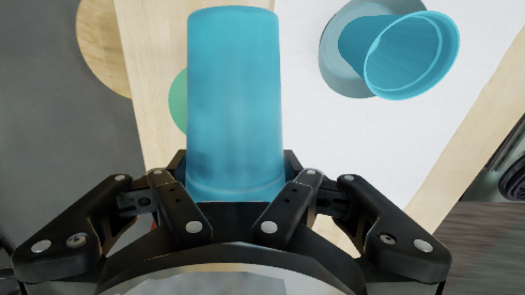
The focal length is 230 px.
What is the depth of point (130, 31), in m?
0.318
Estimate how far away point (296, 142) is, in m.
0.390
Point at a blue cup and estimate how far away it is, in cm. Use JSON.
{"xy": [380, 60], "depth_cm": 28.4}
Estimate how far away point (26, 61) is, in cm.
137.9
